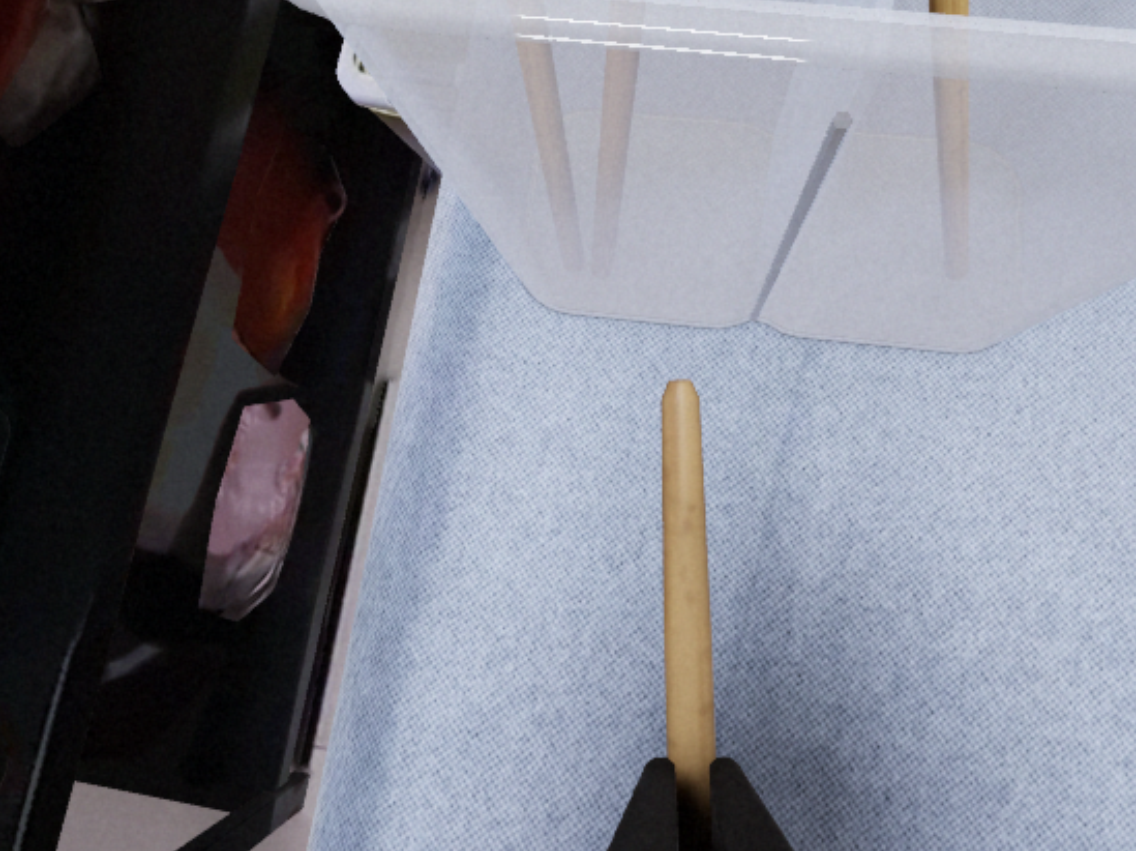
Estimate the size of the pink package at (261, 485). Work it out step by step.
True size ≈ 24.5 cm
Endpoints: (229, 618), (283, 399)
Size in pixels = √((283 − 229)² + (618 − 399)²) = 226 px
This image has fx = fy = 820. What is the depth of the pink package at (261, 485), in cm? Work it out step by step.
Distance = focal length × true size / size in pixels = 820 × 24.5 / 226 = 88.9 cm
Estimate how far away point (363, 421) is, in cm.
102.0
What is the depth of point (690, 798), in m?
0.095
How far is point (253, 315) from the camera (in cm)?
88.9
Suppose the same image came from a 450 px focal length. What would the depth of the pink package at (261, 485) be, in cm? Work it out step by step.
Distance = focal length × true size / size in pixels = 450 × 24.5 / 226 = 48.8 cm
